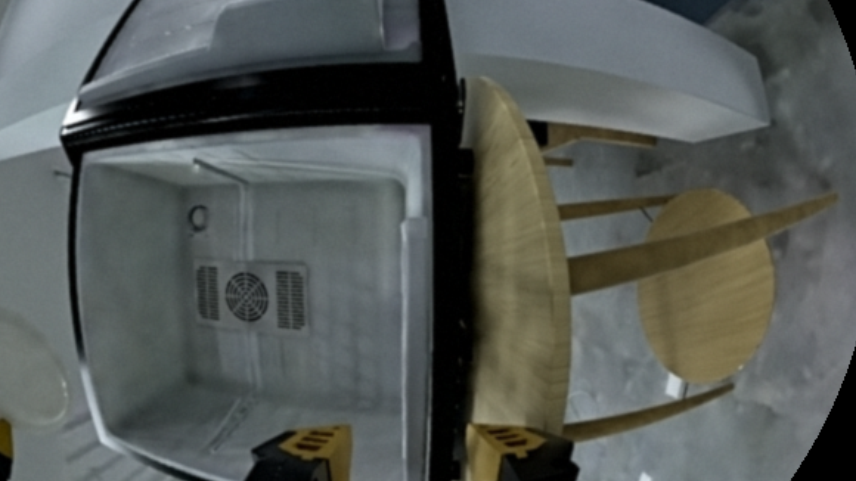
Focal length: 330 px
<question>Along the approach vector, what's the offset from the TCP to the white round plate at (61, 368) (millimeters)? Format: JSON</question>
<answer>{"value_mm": 75}</answer>
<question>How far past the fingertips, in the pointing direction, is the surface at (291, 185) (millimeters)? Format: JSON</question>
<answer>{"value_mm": 318}</answer>
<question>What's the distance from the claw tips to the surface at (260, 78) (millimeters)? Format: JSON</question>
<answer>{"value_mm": 267}</answer>
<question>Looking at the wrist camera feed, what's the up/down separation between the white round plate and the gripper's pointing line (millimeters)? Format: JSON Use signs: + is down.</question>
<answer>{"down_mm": 67}</answer>
